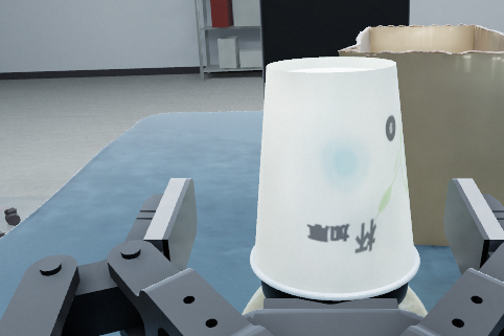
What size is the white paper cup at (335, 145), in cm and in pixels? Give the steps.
True span ≈ 10.5 cm
Opposite edges: (335, 56), (335, 300)
Span in pixels = 300 − 56 = 244 px
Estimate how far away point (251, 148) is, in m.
0.73
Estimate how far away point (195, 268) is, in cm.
42.3
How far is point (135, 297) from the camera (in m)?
0.13
